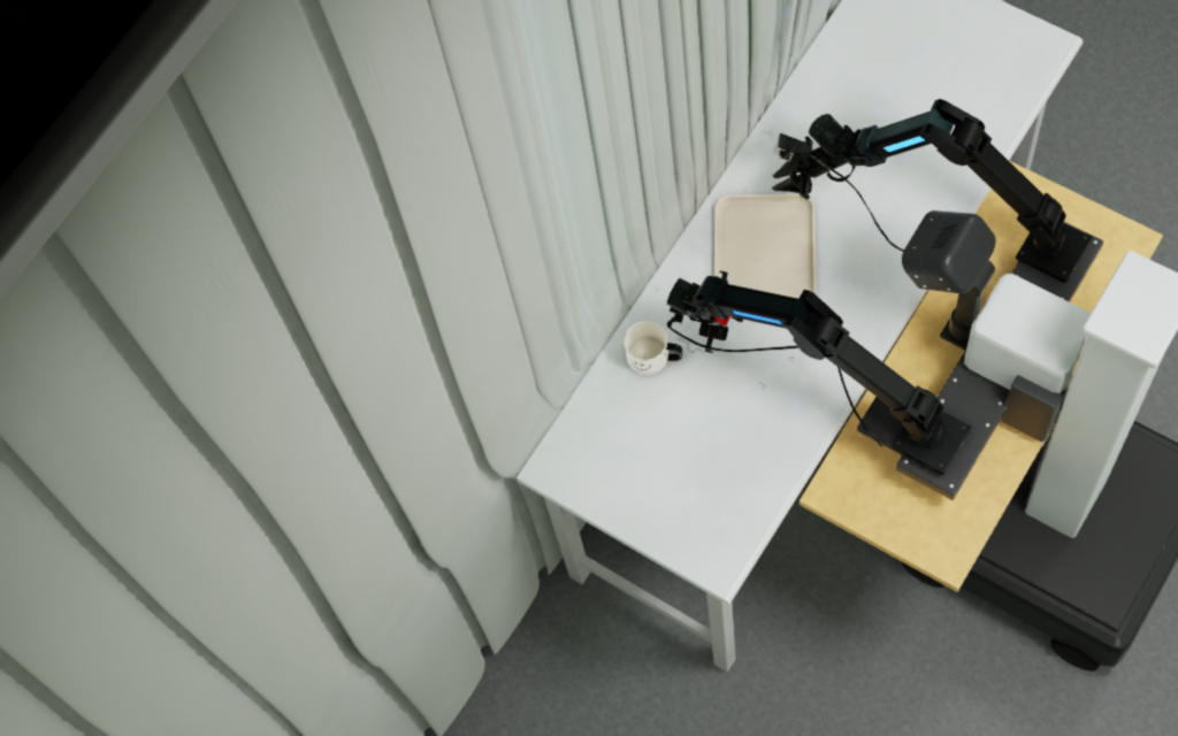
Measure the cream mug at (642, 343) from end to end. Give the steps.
True size: about 11.4 cm
Opposite edges: (628, 329), (664, 365)
Size in the image = sqrt((664 - 628)^2 + (365 - 329)^2) = 51 px
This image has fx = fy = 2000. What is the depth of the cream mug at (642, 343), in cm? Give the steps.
Depth = focal length * true size / size in the image = 2000 * 11.4 / 51 = 447.1 cm
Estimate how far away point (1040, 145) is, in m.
5.317
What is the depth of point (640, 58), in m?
3.666
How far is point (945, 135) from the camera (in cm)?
399.9
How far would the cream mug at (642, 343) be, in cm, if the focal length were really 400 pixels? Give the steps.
Depth = focal length * true size / size in the image = 400 * 11.4 / 51 = 89.4 cm
